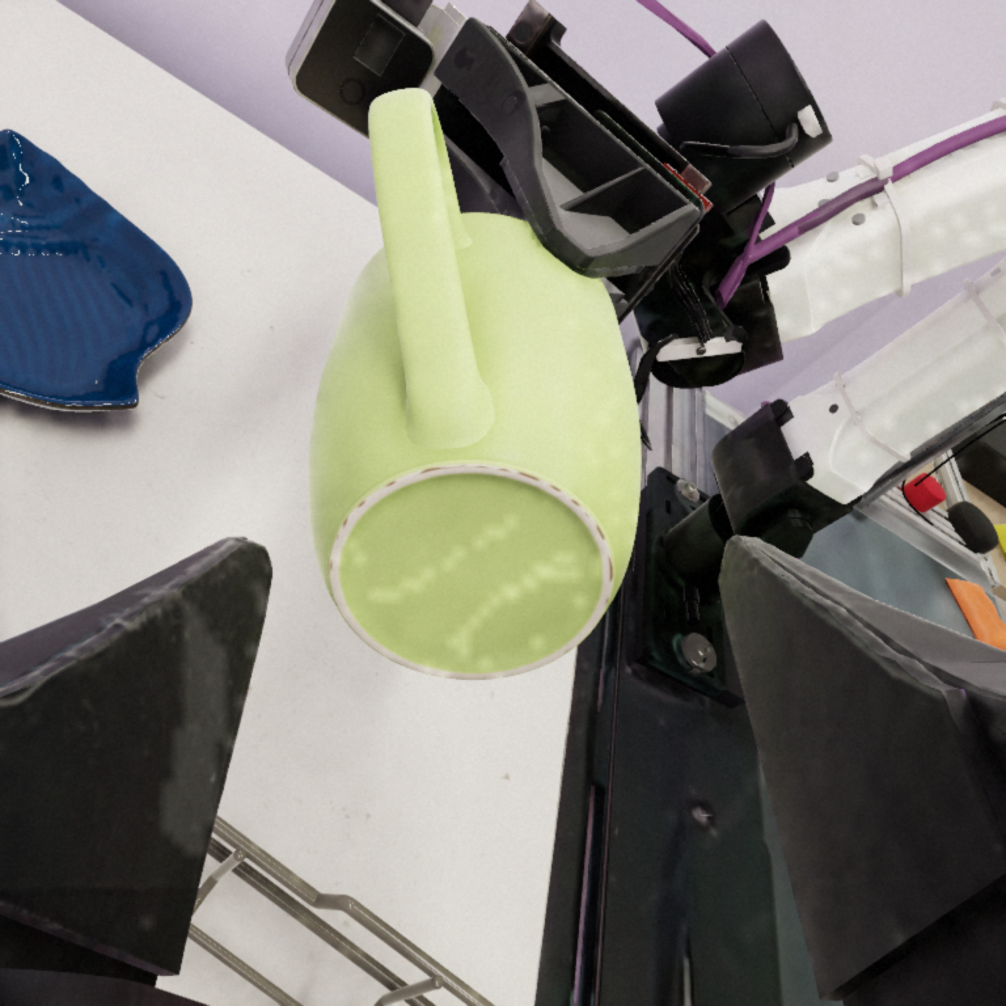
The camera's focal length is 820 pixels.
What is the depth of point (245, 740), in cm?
40.8
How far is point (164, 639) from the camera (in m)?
0.112
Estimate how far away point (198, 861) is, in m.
0.123
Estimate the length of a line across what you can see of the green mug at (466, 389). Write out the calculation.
Real size ≈ 7.1 cm
Edge pixels: (324, 363), (639, 421)
Size in the image = √((639 − 324)² + (421 − 363)²) = 320 px
